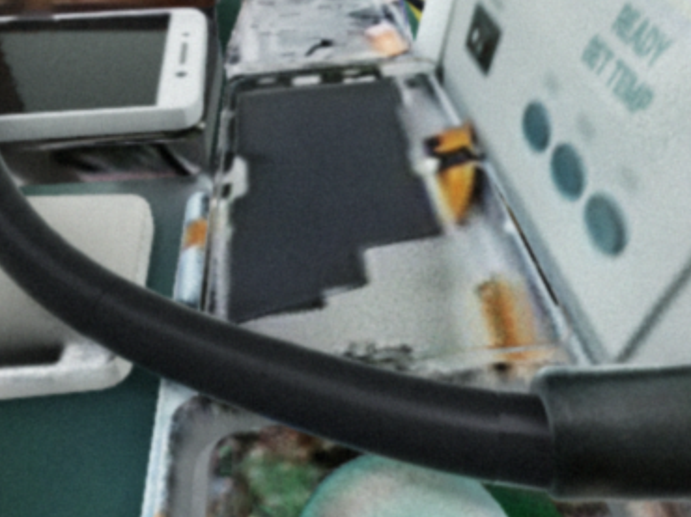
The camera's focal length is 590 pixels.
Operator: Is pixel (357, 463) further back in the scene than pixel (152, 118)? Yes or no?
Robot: no
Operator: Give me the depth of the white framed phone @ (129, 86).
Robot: about 0.201 m
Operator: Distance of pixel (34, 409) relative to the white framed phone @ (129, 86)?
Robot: about 0.115 m
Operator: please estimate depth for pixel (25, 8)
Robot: about 0.238 m
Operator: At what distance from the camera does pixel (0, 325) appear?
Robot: about 0.143 m
